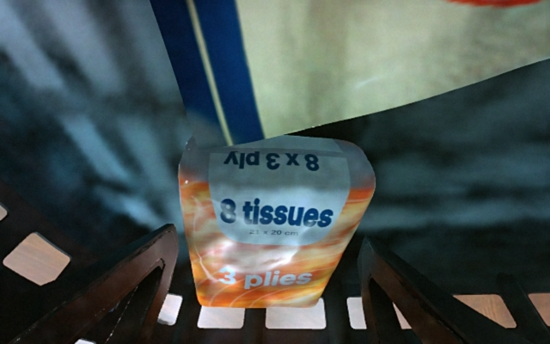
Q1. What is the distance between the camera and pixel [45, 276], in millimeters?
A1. 215

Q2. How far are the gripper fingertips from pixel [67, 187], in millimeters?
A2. 81

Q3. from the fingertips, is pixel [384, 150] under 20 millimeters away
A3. No.

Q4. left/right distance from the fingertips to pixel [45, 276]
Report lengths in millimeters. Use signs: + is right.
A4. -200

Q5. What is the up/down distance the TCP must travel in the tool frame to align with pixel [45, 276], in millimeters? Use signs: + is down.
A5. +112

